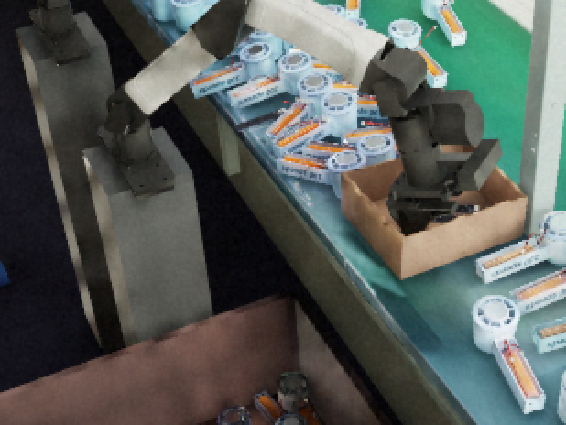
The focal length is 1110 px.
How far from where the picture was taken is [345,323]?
2.593 m

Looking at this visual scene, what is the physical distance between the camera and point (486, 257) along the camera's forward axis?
5.024 ft

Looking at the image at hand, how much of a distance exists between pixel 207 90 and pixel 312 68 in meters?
0.187

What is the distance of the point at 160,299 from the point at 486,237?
2.012 ft

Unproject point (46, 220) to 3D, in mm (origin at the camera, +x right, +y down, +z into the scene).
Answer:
(-621, 22, 2963)

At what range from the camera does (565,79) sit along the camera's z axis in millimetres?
1442

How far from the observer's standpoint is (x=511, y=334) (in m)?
1.397

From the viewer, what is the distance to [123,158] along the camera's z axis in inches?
70.04

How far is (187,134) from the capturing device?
127.28 inches

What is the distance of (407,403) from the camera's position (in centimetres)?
238.9

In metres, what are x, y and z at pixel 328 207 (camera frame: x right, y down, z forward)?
(0.070, -0.007, 1.683)

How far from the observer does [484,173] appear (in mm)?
1449

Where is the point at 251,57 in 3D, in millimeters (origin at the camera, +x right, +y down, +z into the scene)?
(-53, -268, 1930)

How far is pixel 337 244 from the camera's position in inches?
63.60
